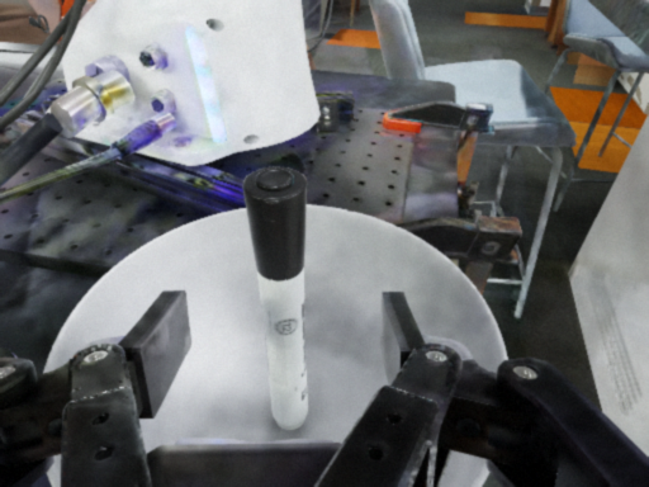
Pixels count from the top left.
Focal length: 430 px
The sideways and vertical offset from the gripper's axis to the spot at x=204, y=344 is 5.0 cm left and 5.3 cm down.
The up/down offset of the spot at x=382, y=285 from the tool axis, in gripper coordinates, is 2.6 cm down.
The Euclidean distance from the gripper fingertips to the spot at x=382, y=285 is 9.2 cm.
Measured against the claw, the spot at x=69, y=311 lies left.
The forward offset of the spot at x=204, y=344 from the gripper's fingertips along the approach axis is 6.2 cm.
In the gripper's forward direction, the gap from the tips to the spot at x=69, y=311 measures 9.8 cm.
